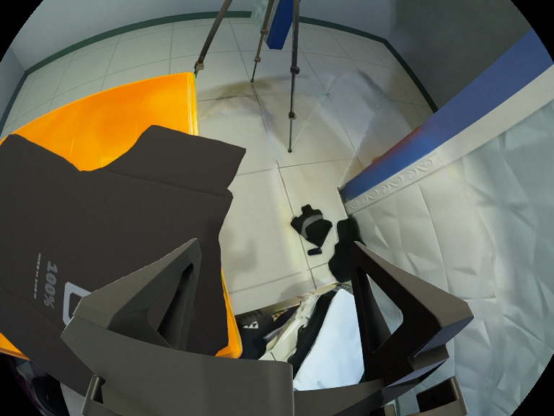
From where the picture was taken, the ring light tripod at (x=293, y=66) is about 519 mm away.
In camera coordinates, the spot at pixel (x=422, y=357) has a depth of 52 mm.
Of the two, the spot at pixel (x=358, y=297) and the spot at pixel (x=333, y=396), the farther is the spot at pixel (x=358, y=297).
